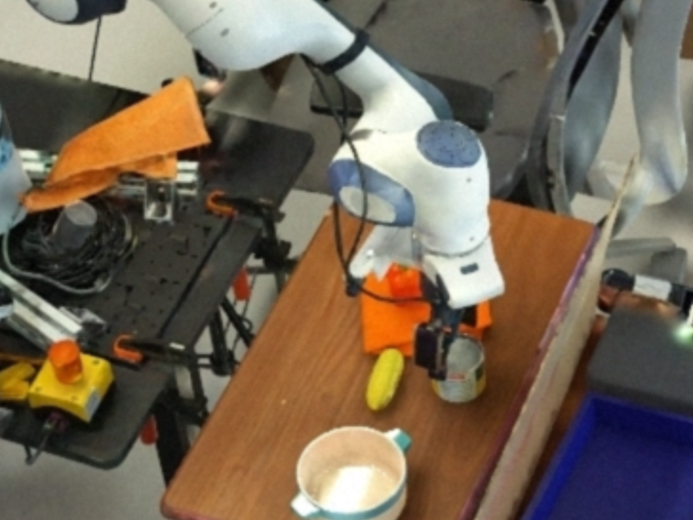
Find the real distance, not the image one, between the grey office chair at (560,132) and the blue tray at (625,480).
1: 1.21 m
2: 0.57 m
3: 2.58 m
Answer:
2
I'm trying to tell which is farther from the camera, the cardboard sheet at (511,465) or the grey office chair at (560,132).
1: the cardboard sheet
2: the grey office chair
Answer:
2
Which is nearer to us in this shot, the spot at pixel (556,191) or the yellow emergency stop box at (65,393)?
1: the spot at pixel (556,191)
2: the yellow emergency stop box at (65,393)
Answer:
2
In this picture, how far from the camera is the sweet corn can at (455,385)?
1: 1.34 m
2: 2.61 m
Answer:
2
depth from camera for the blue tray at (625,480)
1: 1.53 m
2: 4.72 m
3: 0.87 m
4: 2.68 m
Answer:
4
